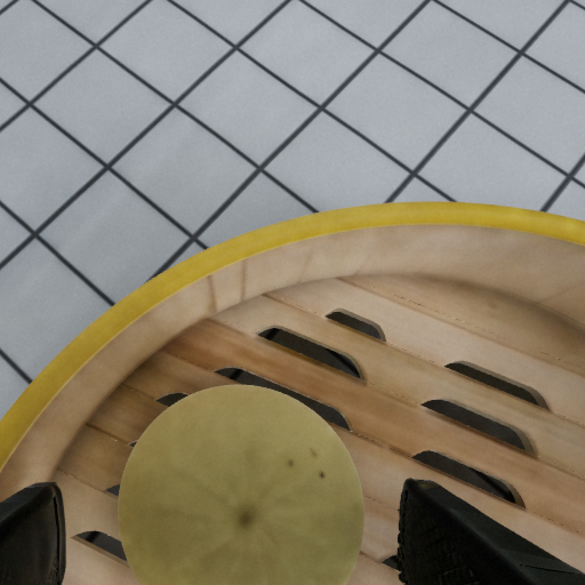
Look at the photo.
Q1. Compute the distance along the gripper's forward axis from the finger tips to the point at (494,448).
a. 29 mm
b. 47 mm
A1. a.

Q2. From the wrist camera view, how far is the point at (573,522) from the fingertips?
a. 220 mm
b. 144 mm
c. 95 mm
d. 62 mm
A2. c.

Q3. Determine whether the point at (494,448) is positioned to the right of the gripper in the frame.
a. Yes
b. No
A3. a.

